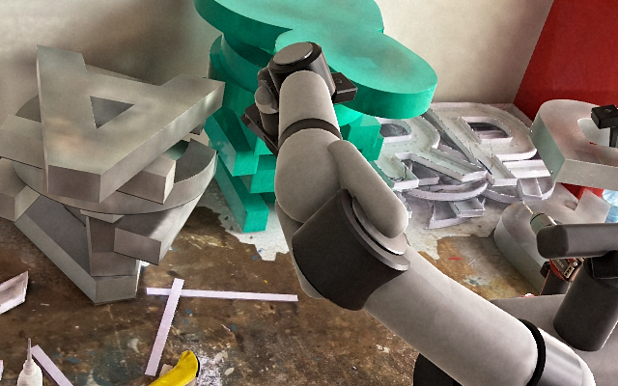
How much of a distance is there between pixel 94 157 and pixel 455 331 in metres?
0.639

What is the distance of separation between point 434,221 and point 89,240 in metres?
0.731

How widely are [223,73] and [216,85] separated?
56 millimetres

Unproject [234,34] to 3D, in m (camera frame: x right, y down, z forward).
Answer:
(-0.136, -0.288, 1.401)

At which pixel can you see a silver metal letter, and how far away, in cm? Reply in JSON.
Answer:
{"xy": [112, 163], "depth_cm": 109.3}

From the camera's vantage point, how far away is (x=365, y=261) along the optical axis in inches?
24.05

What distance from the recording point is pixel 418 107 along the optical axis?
128.8 cm

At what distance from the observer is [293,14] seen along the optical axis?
1.422 meters

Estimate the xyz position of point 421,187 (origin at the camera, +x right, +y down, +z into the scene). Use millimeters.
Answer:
(249, -12, 1712)

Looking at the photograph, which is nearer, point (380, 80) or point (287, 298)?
point (380, 80)

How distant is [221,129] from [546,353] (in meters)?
0.871

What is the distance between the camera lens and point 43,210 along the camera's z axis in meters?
1.377

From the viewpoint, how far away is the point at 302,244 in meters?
0.638

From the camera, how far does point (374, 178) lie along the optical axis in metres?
0.649

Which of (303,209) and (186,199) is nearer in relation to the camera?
(303,209)

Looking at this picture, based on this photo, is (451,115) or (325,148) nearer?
(325,148)

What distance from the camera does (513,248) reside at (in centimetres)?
160.0

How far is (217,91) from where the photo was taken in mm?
1341
